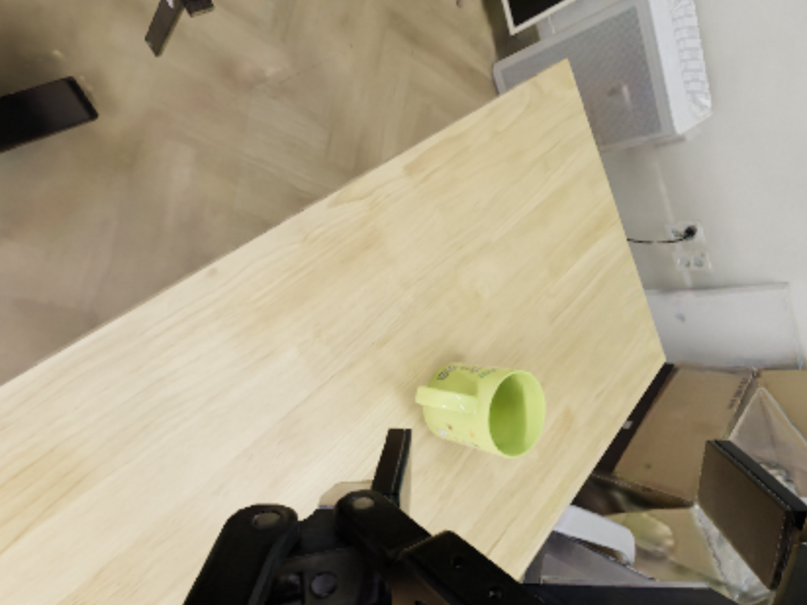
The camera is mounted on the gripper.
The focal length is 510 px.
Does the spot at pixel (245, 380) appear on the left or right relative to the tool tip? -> left
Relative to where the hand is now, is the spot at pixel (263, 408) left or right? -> left
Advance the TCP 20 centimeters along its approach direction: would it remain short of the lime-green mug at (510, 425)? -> yes
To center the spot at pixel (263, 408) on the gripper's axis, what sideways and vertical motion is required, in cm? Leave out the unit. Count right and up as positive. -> (-19.0, -9.2)
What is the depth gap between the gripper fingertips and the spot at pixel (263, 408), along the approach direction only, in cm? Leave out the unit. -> 24.3
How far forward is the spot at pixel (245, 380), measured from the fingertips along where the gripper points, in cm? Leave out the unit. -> 23.9
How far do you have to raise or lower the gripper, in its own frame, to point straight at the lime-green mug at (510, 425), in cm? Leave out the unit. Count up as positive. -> -15.4
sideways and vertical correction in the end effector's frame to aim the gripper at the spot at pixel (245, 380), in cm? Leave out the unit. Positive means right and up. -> (-20.1, -6.7)
